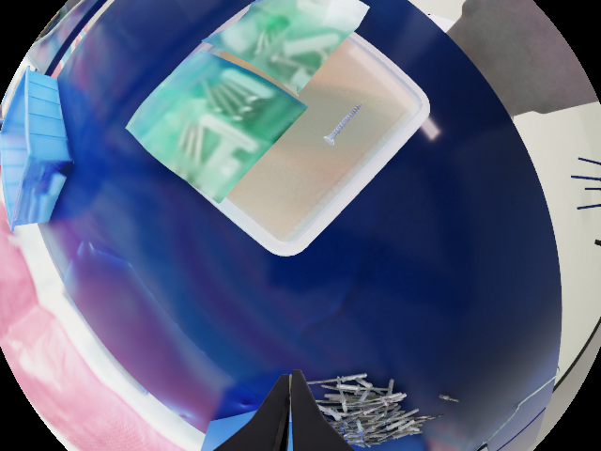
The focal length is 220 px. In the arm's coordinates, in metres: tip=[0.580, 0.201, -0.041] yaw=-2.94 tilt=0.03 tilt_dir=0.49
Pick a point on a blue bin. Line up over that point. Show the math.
Blue bin: at (57, 166)
Where the gripper would land: (296, 316)
Offset right in the picture ≈ -0.196 m
Offset up in the picture ≈ 0.106 m
Picture right, in the arm's axes = (cos(yaw), sin(yaw)) = (cos(-2.94), sin(-2.94)) = (-0.980, -0.200)
Picture up, in the arm's axes = (-sin(yaw), cos(yaw)) = (0.200, -0.980)
Move = offset right × picture right + offset up × picture up = -0.196 × (-0.980, -0.200) + 0.106 × (0.200, -0.980) = (0.213, -0.065) m
Goal = tip + move = (0.580, 0.201) + (0.213, -0.065) = (0.793, 0.136) m
Length of the move = √(0.213² + (-0.065)²) = 0.223 m
Already lined up (within 0.02 m)? 0.223 ≥ 0.02, so no
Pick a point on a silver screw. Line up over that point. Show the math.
Silver screw: at (331, 139)
Where the gripper would land: (296, 316)
Offset right in the picture ≈ 0.017 m
Offset up in the picture ≈ 0.098 m
Picture right, in the arm's axes = (cos(yaw), sin(yaw)) = (cos(-2.94), sin(-2.94)) = (-0.980, -0.200)
Picture up, in the arm's axes = (-sin(yaw), cos(yaw)) = (0.200, -0.980)
Move = offset right × picture right + offset up × picture up = 0.017 × (-0.980, -0.200) + 0.098 × (0.200, -0.980) = (0.003, -0.099) m
Goal = tip + move = (0.580, 0.201) + (0.003, -0.099) = (0.583, 0.102) m
Length of the move = √(0.003² + (-0.099)²) = 0.099 m
Already lined up (within 0.02 m)? 0.099 ≥ 0.02, so no
